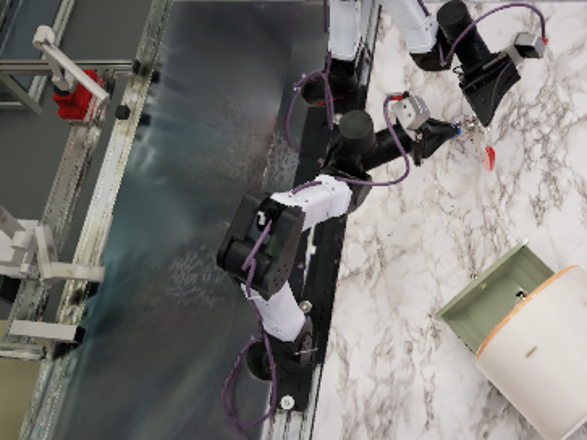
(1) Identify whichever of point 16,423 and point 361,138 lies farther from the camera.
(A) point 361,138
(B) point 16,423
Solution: (B)
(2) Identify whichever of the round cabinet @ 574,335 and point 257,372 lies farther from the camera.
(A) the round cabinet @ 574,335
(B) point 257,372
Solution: (B)
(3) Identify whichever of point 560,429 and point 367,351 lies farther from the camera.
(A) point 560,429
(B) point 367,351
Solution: (B)
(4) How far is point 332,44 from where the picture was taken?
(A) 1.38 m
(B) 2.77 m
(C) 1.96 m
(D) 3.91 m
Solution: (A)
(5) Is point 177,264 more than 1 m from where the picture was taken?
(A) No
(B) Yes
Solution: (B)
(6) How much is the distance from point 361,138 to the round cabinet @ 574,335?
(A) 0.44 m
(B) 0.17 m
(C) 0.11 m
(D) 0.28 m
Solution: (A)
